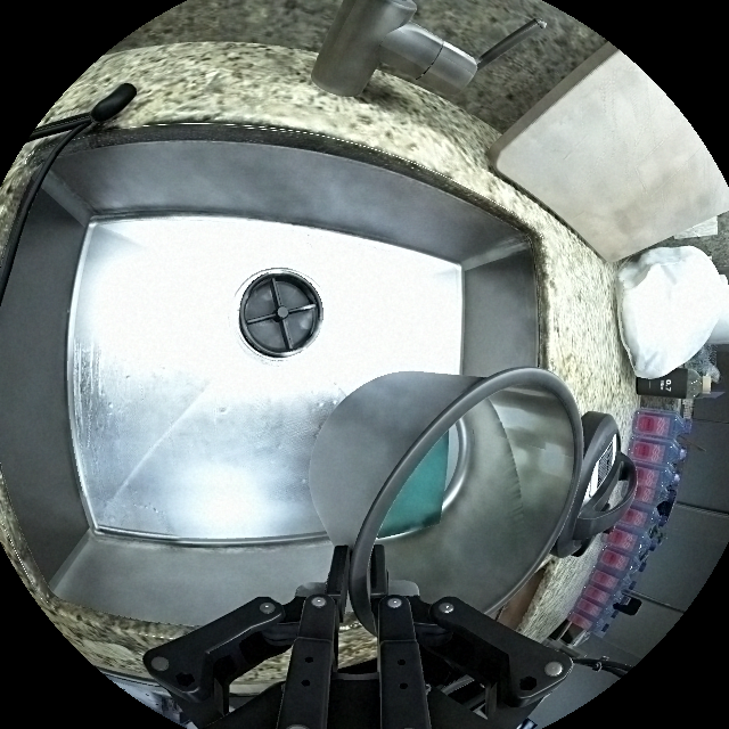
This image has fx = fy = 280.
Question: Find the left/right offset of the sink drain stopper relative to the tips of the gripper. I need it in cm.
Answer: 7.1 centimeters left or so.

Question: The sink drain stopper is how far from the camera? I need it in cm.
Answer: Around 27.4 centimeters.

Question: In the wrist-mounted camera's picture, how far above or below the tool's aim does the sink drain stopper appear? I need it in cm.
Answer: Estimate: 15.6 centimeters up.

